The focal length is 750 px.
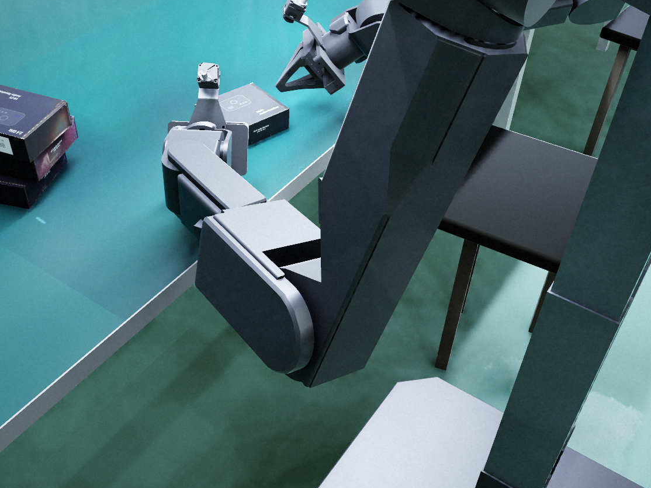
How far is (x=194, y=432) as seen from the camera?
169.7cm

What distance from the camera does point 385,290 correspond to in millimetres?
592

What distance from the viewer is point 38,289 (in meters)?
0.86

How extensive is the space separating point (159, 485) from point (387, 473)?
0.53m

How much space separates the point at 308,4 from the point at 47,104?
65.0cm

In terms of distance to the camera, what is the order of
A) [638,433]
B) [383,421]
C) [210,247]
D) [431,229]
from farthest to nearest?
[638,433], [383,421], [210,247], [431,229]

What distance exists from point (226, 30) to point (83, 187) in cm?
49.0

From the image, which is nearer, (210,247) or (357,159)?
(357,159)

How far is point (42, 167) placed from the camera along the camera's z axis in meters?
0.95

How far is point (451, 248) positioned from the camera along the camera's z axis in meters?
2.19

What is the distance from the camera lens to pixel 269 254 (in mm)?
654

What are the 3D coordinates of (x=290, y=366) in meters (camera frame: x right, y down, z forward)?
(-0.029, 0.101, 0.613)

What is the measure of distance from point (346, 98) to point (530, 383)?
1.832 feet

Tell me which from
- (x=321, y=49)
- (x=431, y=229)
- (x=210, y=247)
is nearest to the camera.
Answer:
(x=431, y=229)

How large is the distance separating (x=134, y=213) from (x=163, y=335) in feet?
3.22

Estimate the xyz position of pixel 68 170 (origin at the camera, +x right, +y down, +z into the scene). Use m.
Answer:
(-0.357, -0.103, 1.030)

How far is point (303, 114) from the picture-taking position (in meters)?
1.16

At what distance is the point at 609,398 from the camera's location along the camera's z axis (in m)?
1.82

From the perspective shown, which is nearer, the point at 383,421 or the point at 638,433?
the point at 383,421

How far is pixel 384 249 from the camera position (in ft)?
1.79

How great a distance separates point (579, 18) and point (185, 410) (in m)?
1.20

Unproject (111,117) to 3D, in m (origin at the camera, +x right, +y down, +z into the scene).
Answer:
(-0.326, -0.192, 1.129)

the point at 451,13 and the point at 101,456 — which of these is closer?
the point at 451,13
